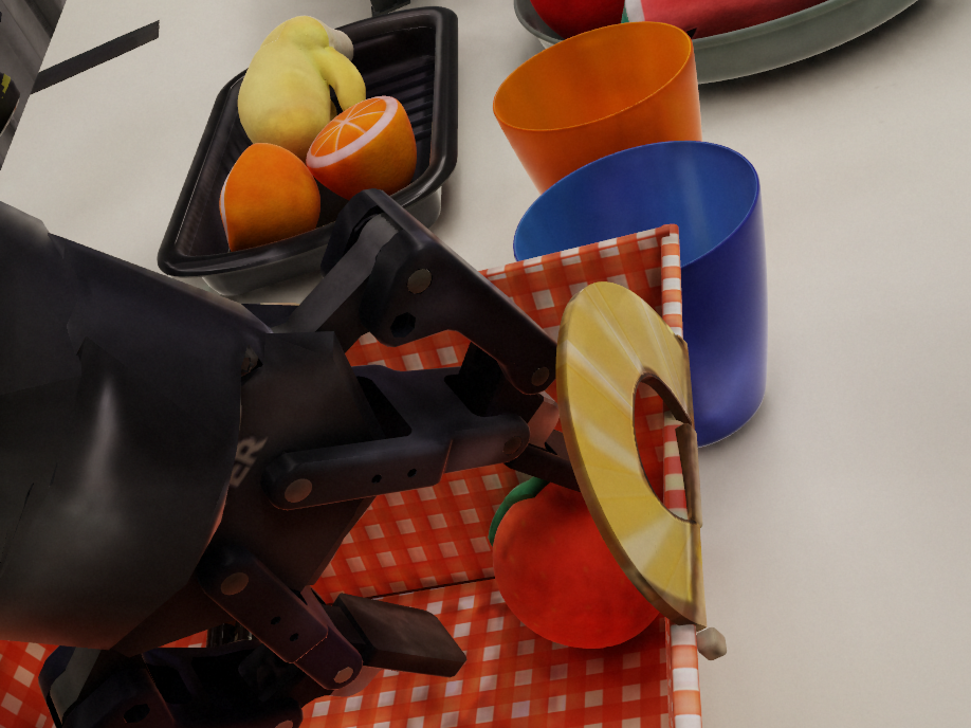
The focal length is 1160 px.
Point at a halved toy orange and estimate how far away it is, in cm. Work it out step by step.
Location: (376, 160)
Opposite edges: (315, 178), (412, 129)
Apparent size = √((412 − 315)² + (178 − 129)²) = 109 px
Real size ≈ 5.3 cm
Distance = focal length × real size / apparent size = 1160 × 5.3 / 109 = 56.4 cm
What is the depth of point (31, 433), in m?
0.176
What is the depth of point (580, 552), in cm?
30.4
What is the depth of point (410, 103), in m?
0.662
